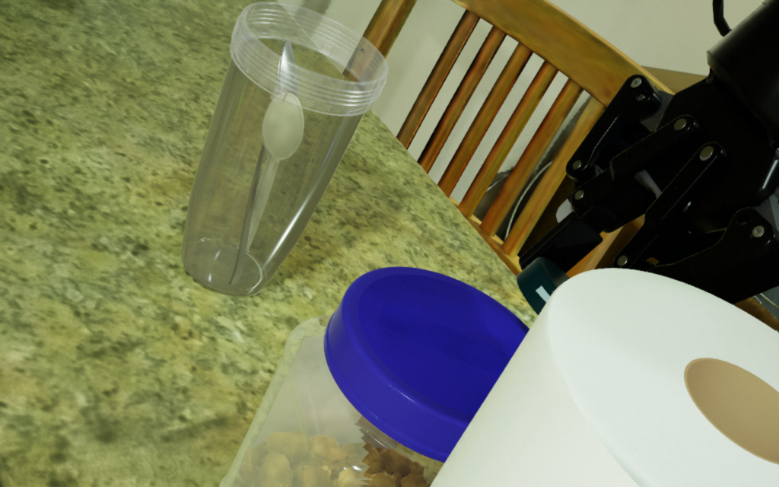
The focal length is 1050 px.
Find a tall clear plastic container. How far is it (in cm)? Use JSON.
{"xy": [232, 219], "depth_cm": 69.7}
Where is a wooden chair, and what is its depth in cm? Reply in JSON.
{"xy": [561, 42], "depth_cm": 140.5}
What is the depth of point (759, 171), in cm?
42.5
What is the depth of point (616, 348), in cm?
32.7
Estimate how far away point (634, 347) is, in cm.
33.3
